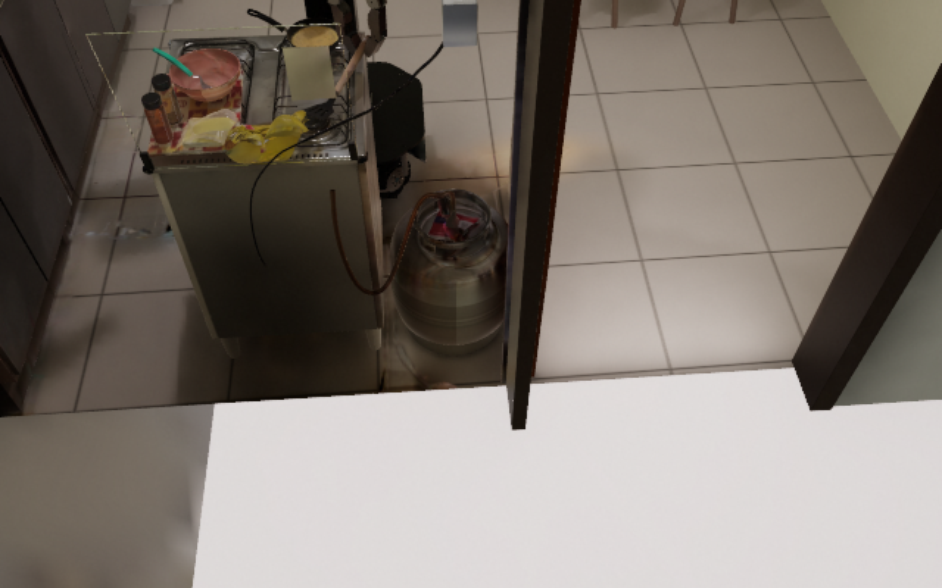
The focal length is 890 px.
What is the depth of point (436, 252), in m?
2.375
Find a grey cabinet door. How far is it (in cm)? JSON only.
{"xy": [59, 87], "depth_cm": 276.0}
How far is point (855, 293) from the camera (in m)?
2.225
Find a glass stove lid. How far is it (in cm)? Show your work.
Location: (268, 91)
Endpoints: (117, 104), (348, 83)
Apparent size = sqrt((348 - 117)**2 + (104 - 83)**2) = 232 px
Actual size ~ 46.3 cm
Distance from the camera = focal length * actual size / apparent size = 890 * 46.3 / 232 = 177.6 cm
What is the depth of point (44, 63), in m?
2.661
